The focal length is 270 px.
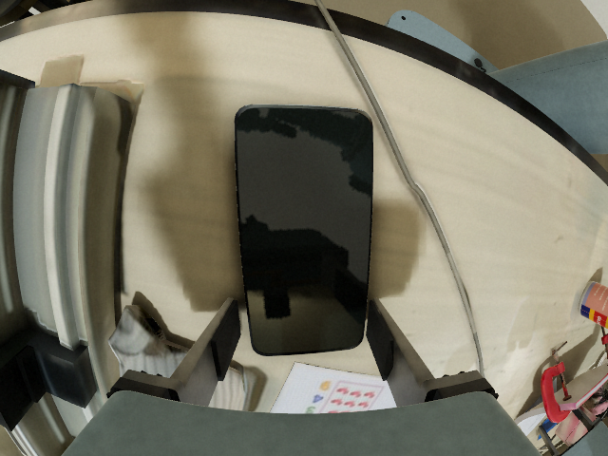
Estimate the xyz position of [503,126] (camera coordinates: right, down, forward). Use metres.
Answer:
(0.175, -0.089, 0.186)

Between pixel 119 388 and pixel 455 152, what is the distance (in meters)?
0.247

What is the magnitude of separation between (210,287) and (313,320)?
7.5 cm

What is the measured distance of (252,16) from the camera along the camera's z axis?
146 mm

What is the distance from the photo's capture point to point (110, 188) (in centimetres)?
14.2

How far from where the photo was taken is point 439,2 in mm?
809

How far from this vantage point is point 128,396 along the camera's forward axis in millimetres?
69

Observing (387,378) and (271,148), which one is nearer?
(387,378)

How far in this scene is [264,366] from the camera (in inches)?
7.65

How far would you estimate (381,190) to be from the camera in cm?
18.1

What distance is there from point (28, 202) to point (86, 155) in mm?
51

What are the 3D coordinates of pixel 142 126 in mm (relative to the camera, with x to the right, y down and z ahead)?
(-107, -67, 151)

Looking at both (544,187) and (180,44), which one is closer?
(180,44)

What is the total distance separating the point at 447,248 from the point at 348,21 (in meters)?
0.185

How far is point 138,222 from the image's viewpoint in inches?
6.38

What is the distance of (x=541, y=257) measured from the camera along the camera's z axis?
0.221 metres

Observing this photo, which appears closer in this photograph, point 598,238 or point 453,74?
point 453,74
